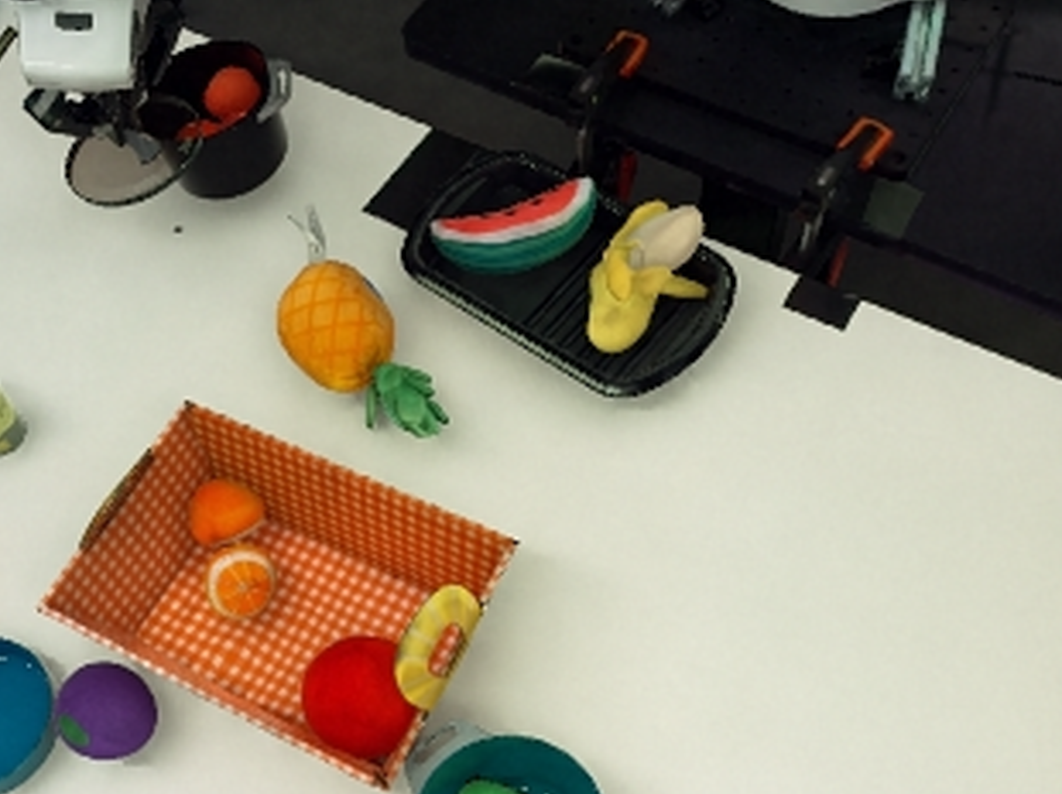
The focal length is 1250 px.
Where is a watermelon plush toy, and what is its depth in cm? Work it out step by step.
Pixel: (553, 227)
Opposite edges: (445, 256), (592, 212)
Size in the image = sqrt((592 - 445)^2 + (256 - 212)^2) = 153 px
True size ≈ 11.8 cm
Distance from the camera = focal length * true size / size in the image = 1250 * 11.8 / 153 = 96.4 cm
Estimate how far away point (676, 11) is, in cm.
104.8
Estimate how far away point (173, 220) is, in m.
1.08
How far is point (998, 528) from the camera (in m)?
0.85
